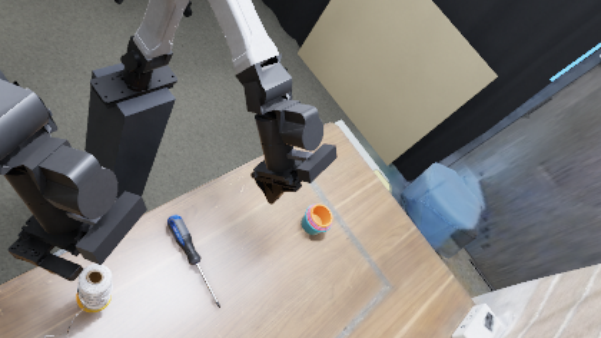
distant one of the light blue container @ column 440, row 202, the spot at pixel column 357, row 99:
The spot at pixel column 357, row 99.
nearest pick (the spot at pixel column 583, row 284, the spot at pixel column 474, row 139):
The spot at pixel column 583, row 284.
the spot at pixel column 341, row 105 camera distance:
2.70 m.
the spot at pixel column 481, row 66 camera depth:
2.06 m.
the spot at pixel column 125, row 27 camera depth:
2.23 m.
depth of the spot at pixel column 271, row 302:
0.90 m.
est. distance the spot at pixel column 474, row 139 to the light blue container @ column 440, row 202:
0.42 m.
